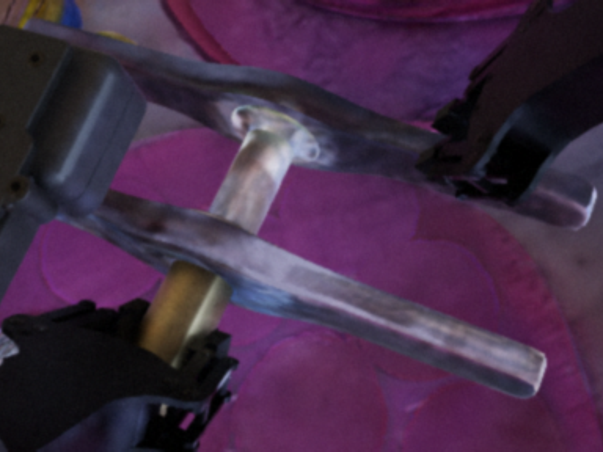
Prompt: Checking: how far is the surface at column 537, row 116 from the surface at column 387, row 218?
Response: 0.190 metres

Prompt: Checking: how far is the surface at column 236, row 433 from the surface at column 127, row 336?
Response: 0.099 metres

Prompt: Checking: how far is the surface at column 214, row 135 from the surface at column 453, row 203?
Response: 0.156 metres

Prompt: Distance of the surface at column 110, row 369 from the lens?
Response: 0.313 metres

Prompt: Camera-to-surface at column 537, row 116 range?
Response: 0.308 metres

Prompt: From where this photo was taken, how far away is the surface at column 236, row 433?
Response: 0.442 metres

Prompt: Depth of the surface at column 387, row 218 from the viewer?
Response: 0.492 metres

Prompt: Could you estimate how far the surface at column 453, row 203 is from the camera?
Response: 0.491 metres

